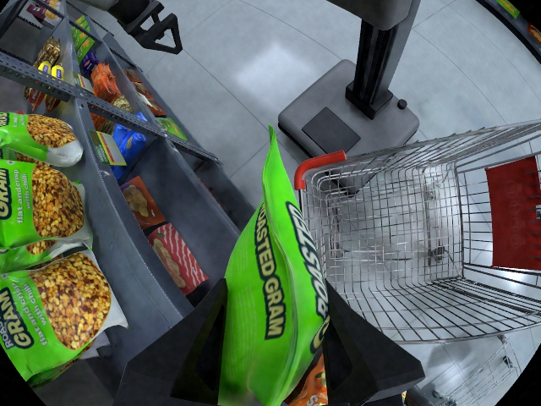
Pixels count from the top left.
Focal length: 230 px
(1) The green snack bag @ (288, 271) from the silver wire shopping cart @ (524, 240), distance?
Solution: 63.3 centimeters
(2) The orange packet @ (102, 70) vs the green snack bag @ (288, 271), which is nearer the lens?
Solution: the green snack bag
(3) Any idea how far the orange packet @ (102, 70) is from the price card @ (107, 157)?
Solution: 87.3 centimeters
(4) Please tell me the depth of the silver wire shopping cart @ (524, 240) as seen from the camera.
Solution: 28.7 centimeters
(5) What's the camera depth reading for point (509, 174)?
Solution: 32.9 centimeters
